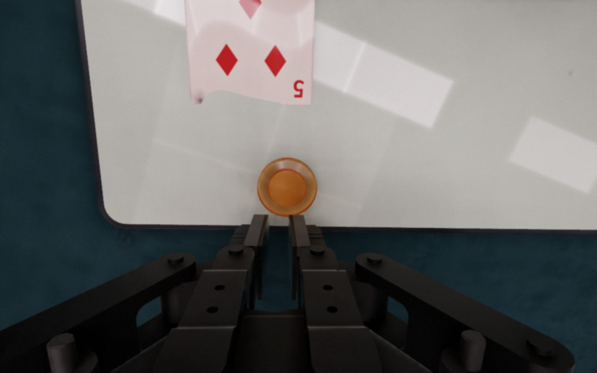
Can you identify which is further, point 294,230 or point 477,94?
point 477,94

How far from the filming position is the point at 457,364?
78 mm

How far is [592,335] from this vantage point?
0.205 meters

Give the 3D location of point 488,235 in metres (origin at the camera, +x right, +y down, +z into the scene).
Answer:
(0.104, 0.027, 0.187)

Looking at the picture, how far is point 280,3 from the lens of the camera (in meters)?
0.151

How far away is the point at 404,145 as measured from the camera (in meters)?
0.169

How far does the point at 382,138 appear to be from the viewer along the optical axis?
16.8cm

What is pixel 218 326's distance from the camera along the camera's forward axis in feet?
0.231

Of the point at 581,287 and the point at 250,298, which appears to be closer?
the point at 250,298

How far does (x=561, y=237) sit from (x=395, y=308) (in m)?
0.099

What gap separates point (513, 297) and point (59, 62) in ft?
0.878

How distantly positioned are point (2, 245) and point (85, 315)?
144 mm

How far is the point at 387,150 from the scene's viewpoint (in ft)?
0.555

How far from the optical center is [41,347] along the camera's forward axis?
0.236 feet

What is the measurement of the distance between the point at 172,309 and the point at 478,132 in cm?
15.6

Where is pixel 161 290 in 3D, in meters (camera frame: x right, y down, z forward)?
(-0.039, 0.030, 0.098)

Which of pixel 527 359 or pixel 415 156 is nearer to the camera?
pixel 527 359
